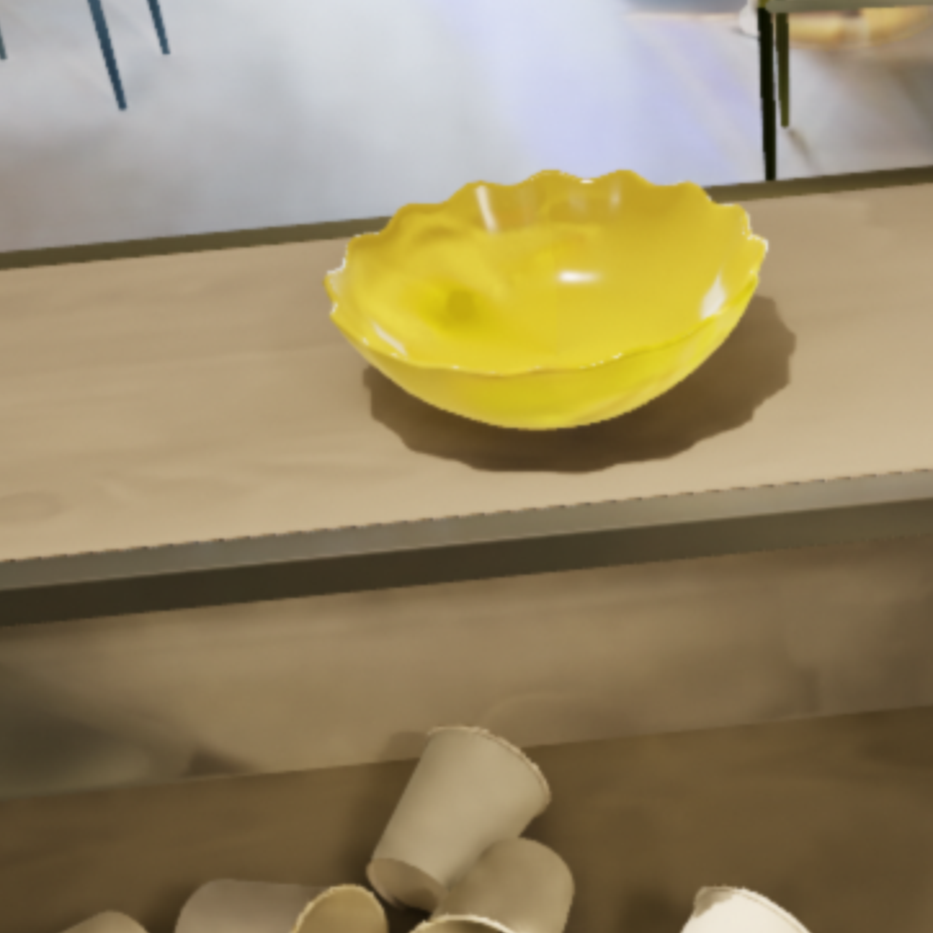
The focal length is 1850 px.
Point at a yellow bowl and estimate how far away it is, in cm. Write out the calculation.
Position in the image: (509, 295)
Edge pixels: (330, 298), (749, 298)
Size in pixels = 749 - 330 = 419 px
Physical size: about 18.6 cm
Depth = focal length * physical size / size in pixels = 1850 * 18.6 / 419 = 82.1 cm
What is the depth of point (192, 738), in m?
1.059
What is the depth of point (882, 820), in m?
1.013
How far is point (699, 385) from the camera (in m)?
0.817
